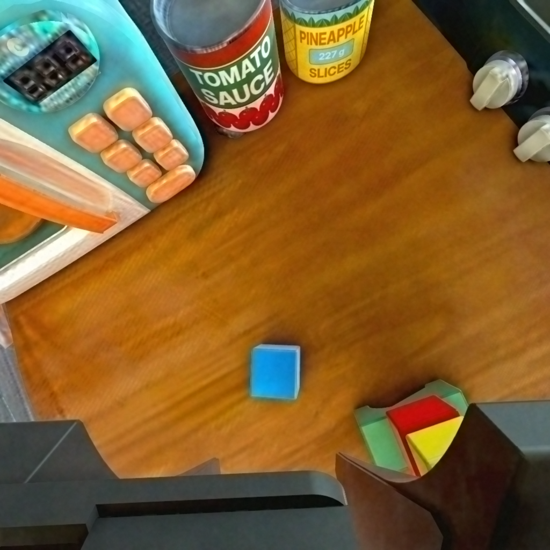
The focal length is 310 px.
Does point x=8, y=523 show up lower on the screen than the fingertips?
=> yes
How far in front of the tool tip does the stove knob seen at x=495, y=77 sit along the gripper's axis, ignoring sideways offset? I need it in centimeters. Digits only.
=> 11.2
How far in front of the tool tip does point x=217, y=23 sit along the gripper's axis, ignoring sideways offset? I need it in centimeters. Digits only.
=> 10.9
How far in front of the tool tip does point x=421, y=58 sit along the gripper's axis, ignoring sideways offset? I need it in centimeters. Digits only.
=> 16.4
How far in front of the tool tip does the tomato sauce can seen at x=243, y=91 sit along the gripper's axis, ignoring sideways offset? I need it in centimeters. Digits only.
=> 12.3
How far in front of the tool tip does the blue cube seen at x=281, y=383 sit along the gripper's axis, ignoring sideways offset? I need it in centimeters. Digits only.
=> 4.8
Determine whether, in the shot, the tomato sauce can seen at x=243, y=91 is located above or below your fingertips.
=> above
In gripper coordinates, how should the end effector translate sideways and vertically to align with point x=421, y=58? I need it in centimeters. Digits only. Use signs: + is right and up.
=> (11.5, 21.2)
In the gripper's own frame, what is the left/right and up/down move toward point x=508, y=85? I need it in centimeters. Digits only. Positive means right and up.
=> (15.0, 18.2)
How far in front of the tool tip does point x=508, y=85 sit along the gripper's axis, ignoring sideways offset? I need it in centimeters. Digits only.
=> 11.2
